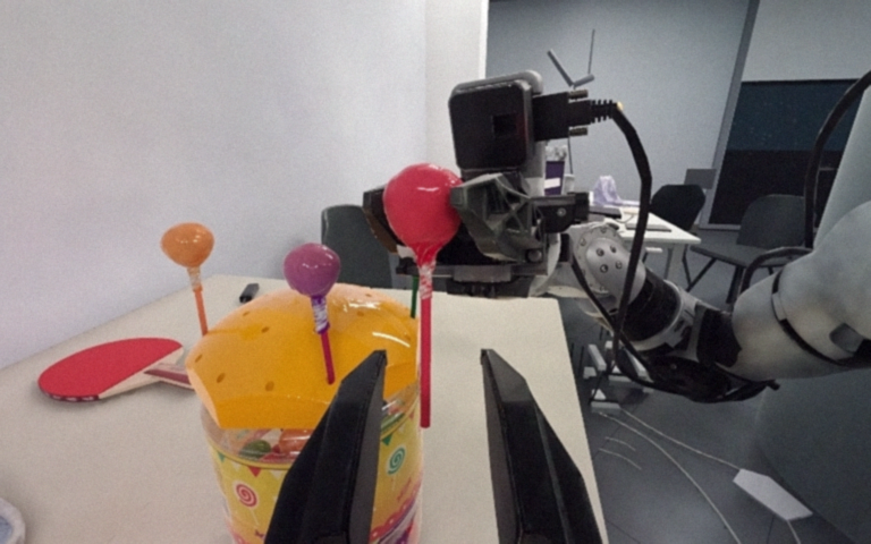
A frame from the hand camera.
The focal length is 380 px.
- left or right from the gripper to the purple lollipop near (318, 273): left
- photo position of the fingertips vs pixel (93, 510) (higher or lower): higher
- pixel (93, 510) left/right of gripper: left
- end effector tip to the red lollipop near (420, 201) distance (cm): 4.7
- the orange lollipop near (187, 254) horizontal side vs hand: left
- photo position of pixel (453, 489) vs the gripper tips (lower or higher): lower
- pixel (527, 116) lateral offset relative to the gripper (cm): right 4.6
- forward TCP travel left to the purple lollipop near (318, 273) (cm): 6.3
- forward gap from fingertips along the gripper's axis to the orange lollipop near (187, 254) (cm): 11.0
